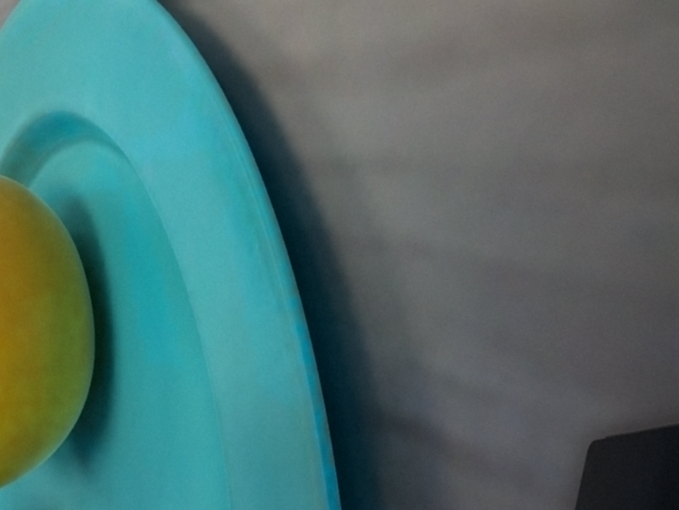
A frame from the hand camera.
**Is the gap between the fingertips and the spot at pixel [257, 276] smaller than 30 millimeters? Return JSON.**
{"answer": false}

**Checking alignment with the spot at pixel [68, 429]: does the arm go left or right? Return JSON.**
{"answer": "left"}

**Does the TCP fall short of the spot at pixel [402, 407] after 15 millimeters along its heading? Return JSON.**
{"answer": true}

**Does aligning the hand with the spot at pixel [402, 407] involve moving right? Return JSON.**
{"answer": true}

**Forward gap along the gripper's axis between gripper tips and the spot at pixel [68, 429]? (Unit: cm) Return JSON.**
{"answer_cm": 9.1}

